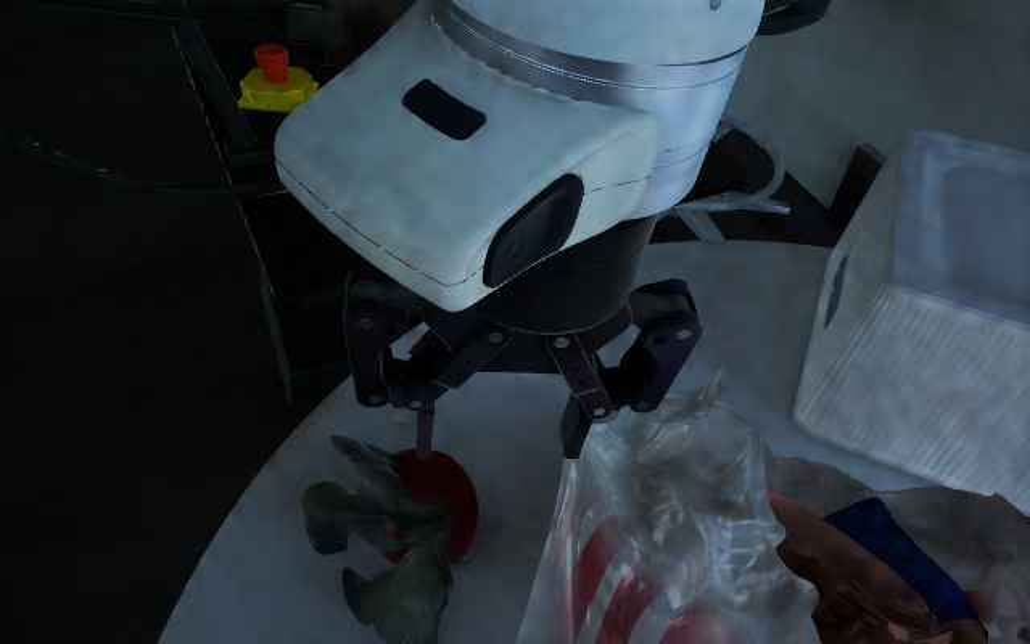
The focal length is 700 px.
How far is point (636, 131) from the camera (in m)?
0.165
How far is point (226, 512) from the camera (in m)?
1.319
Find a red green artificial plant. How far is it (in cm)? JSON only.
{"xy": [387, 512], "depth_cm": 45.1}
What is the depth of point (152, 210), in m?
1.970
